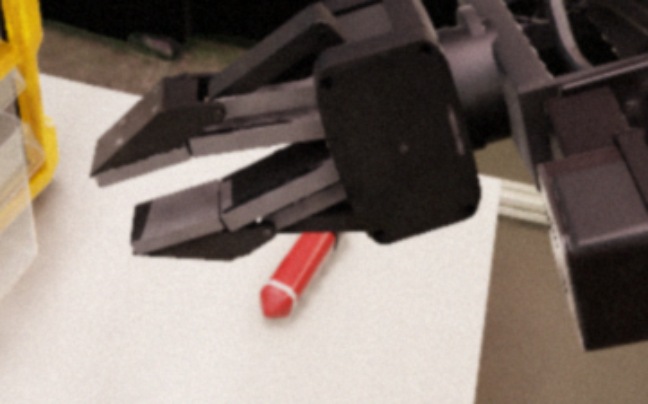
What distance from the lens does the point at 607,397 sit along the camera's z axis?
1.303 meters

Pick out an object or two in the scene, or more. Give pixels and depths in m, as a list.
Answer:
- handle (286, 281): 0.555 m

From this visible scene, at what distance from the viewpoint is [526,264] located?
1.451m

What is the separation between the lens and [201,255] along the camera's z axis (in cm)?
37.1

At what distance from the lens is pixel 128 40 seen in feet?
5.527

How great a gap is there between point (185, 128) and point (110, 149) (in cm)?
3.2

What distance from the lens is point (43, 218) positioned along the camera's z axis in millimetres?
593

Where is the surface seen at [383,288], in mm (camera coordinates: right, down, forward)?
(36, 53, 587)

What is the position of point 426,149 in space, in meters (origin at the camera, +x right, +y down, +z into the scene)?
(0.036, -0.018, 0.336)

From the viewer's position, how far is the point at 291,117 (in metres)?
0.343

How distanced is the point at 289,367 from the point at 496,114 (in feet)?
0.829

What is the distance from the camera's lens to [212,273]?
57.9 centimetres

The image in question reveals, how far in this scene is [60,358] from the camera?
52.4cm

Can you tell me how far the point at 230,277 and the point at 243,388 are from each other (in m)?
0.079

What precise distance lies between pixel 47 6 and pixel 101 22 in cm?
11.0
